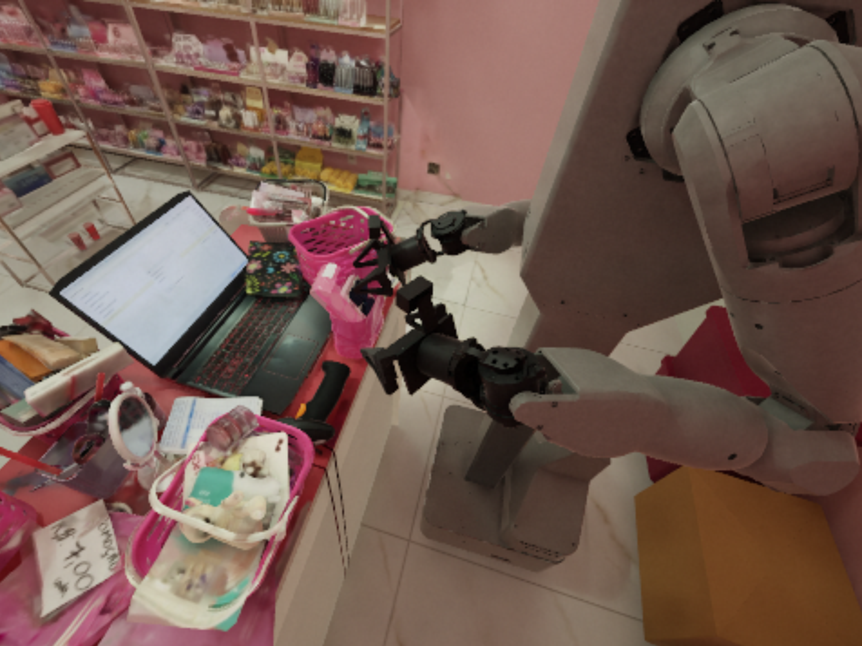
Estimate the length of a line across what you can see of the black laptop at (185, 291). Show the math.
True size ≈ 45.3 cm
Edge pixels: (114, 238), (304, 381)
Size in pixels = √((304 - 114)² + (381 - 238)²) = 238 px
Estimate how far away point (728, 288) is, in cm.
39.7
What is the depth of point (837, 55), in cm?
26.6
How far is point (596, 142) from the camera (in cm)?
47.2
